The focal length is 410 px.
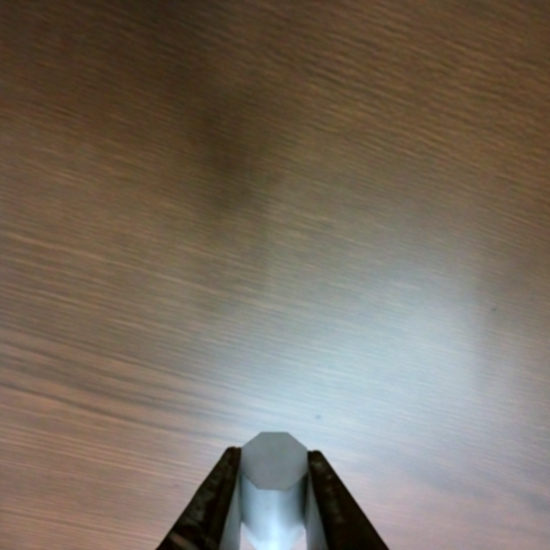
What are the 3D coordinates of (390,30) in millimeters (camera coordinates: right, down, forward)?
(31, -66, 111)

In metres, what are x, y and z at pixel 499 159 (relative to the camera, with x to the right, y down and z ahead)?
(0.068, -0.035, 0.124)

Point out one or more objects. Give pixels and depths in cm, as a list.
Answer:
- pin (282, 517): 8.3 cm

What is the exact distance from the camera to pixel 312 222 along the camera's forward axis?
13.2 cm

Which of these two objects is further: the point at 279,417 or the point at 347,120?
the point at 279,417

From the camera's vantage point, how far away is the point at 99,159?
0.124 m

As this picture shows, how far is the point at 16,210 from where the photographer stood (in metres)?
0.130

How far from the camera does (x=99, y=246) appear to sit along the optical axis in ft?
0.442

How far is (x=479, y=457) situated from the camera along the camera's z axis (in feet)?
0.567

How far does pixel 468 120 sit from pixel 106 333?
138 millimetres

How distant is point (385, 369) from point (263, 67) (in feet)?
0.365

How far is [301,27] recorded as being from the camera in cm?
11.0

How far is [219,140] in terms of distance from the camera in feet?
0.400

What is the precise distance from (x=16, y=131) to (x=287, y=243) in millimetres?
87

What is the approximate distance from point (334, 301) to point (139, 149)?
80 millimetres

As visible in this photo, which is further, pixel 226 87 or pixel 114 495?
pixel 114 495

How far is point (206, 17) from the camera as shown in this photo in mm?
109
